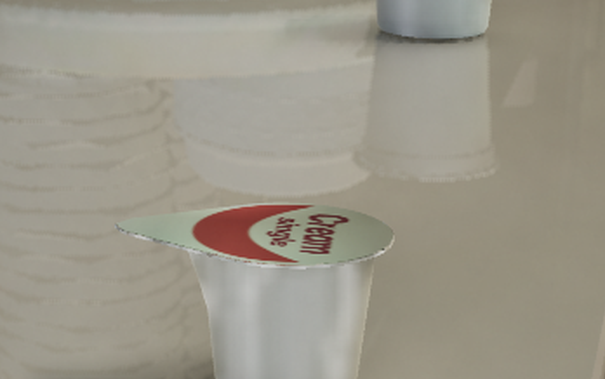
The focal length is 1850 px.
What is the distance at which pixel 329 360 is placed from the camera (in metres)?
0.299

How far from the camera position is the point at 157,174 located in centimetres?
44.2

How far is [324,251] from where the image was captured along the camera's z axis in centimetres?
29.5

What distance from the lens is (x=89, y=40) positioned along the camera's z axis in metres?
0.594

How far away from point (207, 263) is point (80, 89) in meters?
0.236

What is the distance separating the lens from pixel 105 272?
1.216 feet

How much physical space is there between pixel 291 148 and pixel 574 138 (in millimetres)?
76

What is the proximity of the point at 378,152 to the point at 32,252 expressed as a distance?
115 millimetres

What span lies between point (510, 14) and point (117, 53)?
15.2 centimetres

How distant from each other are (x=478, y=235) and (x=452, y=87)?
144 millimetres

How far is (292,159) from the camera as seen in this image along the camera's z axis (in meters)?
0.458

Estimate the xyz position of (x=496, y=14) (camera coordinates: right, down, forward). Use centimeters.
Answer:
(6.8, -6.1, 65.2)

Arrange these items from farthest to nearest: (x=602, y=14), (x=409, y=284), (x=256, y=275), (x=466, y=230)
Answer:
(x=602, y=14) > (x=466, y=230) > (x=409, y=284) > (x=256, y=275)

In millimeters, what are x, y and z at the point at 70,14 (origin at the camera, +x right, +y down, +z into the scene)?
(-80, -60, 637)

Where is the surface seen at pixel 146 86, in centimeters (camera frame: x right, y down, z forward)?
(-4.5, -3.0, 53.3)

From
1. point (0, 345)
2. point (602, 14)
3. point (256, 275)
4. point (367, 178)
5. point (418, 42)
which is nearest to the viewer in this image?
point (256, 275)

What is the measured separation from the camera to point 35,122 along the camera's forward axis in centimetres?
48.9

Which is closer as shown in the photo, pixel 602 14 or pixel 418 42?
pixel 418 42

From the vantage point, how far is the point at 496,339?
1.112ft

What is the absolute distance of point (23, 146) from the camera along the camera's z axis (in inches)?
18.27

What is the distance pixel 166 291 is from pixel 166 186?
74mm

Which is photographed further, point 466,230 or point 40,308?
point 466,230

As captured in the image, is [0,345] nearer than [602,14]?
Yes
